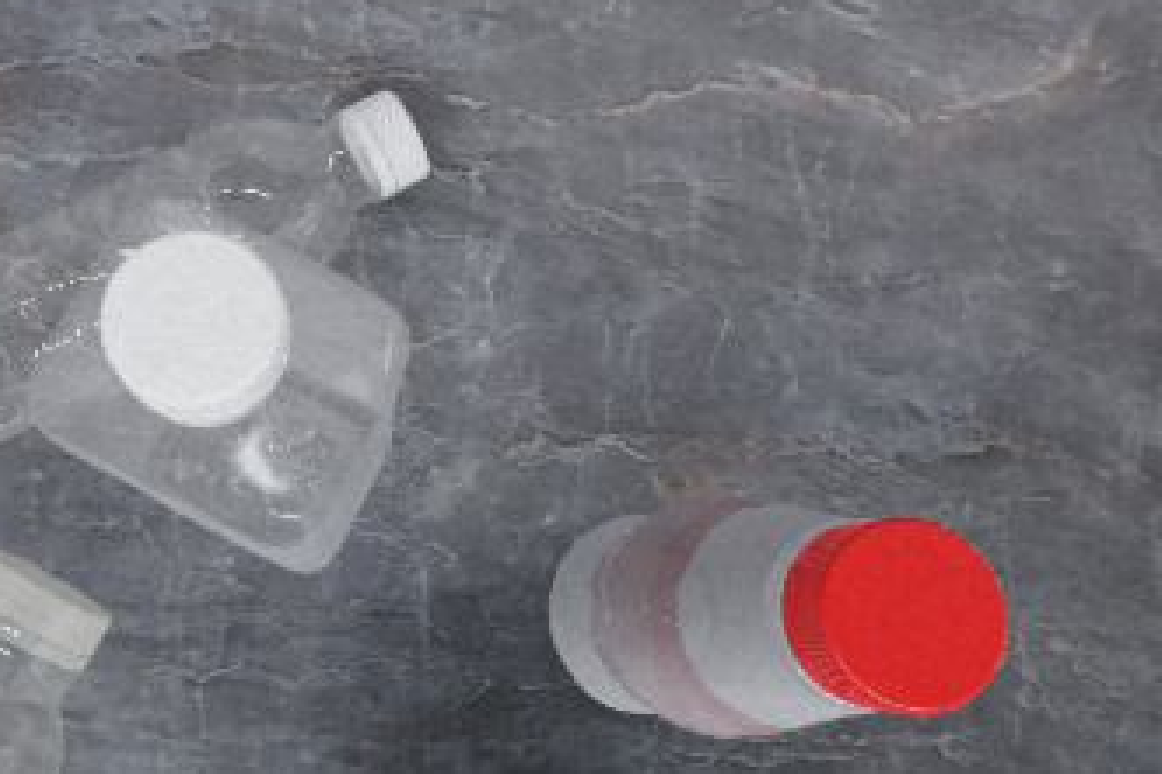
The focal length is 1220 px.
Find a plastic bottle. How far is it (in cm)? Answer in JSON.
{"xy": [638, 579], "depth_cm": 26.9}
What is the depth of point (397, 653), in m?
0.370
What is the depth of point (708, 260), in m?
0.407
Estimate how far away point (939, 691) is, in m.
0.184
